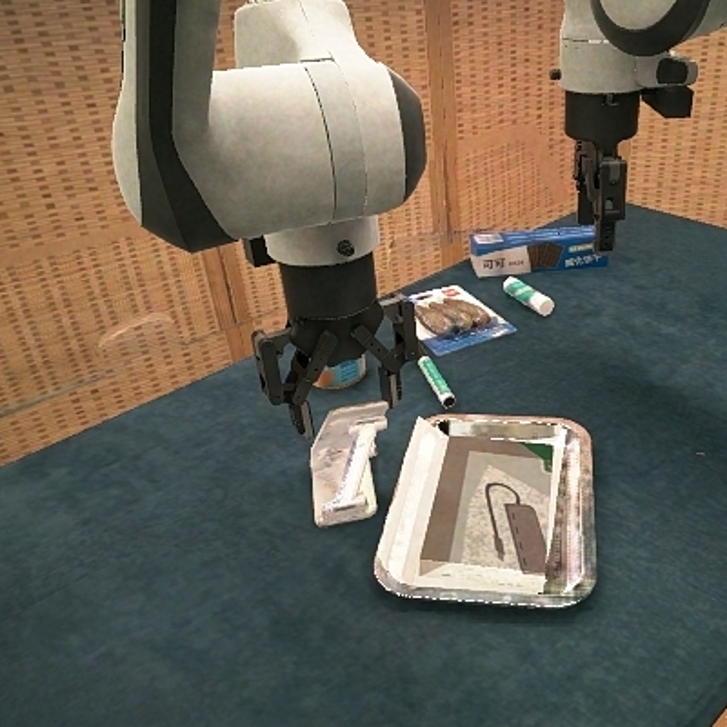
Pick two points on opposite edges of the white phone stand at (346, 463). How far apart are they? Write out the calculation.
True size ~ 6.0 cm
Edges: (311, 459), (370, 467)
Size in the image = sqrt((370 - 311)**2 + (467 - 459)**2) = 60 px
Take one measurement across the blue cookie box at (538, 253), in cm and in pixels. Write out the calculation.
True size ~ 7.1 cm
Edges: (537, 229), (540, 272)
Size in the image = sqrt((540 - 537)**2 + (272 - 229)**2) = 43 px
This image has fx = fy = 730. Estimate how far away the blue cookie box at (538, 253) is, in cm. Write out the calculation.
Depth = focal length * true size / size in the image = 730 * 7.1 / 43 = 120.5 cm
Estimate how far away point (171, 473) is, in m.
0.76
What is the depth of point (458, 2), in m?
1.43
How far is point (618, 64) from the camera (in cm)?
68.4
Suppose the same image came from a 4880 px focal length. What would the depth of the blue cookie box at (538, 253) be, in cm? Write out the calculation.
Depth = focal length * true size / size in the image = 4880 * 7.1 / 43 = 805.8 cm
